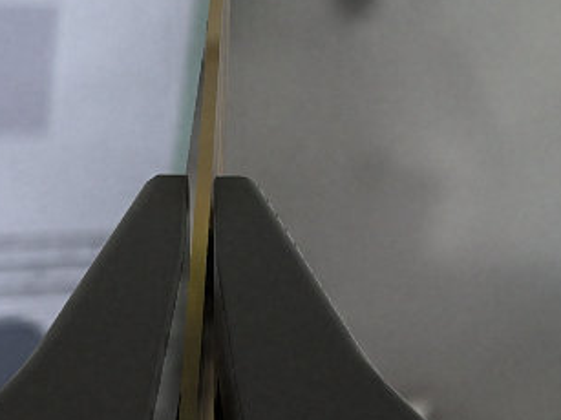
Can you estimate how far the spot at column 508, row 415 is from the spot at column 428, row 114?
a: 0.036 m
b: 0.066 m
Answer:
b
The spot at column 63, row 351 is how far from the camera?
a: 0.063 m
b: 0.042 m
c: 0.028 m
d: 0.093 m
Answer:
a
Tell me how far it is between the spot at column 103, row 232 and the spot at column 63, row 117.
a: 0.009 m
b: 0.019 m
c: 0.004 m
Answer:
b
